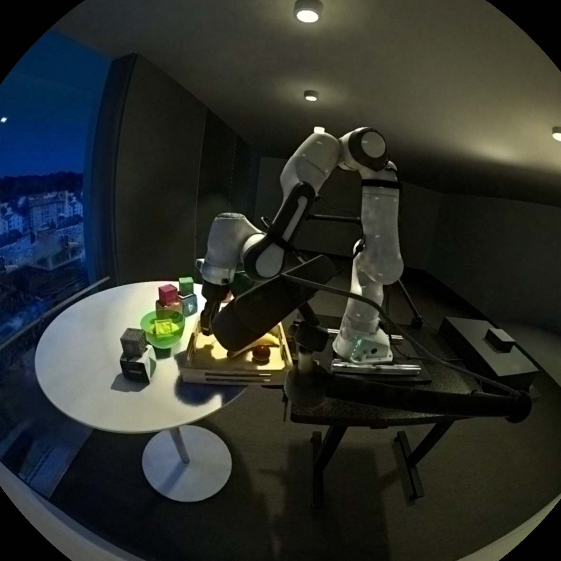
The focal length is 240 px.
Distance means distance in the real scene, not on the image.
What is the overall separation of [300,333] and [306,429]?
67.36 inches

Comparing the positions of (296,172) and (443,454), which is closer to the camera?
(296,172)

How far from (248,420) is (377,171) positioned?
5.742 feet

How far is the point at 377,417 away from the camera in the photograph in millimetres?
562

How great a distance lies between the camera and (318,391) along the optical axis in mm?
217

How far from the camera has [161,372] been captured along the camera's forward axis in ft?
1.916

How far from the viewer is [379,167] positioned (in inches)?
20.98

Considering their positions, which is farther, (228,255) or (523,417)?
(228,255)

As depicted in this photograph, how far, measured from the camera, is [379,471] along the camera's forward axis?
1179 millimetres

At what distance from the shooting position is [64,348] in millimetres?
551

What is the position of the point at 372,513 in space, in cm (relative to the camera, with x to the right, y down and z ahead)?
(54.4, 140.1, 88.1)

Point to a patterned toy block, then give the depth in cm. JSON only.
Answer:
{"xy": [133, 365], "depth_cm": 50.5}

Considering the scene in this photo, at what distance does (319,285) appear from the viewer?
0.191 metres

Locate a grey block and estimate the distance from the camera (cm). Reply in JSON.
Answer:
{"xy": [138, 338], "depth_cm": 51.4}

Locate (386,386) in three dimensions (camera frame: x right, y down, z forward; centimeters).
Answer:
(11.0, 11.0, 21.5)

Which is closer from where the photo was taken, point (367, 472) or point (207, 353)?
point (207, 353)

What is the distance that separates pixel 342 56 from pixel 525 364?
203.9cm

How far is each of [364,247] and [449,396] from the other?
50.0 cm

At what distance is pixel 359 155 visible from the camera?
50.2cm
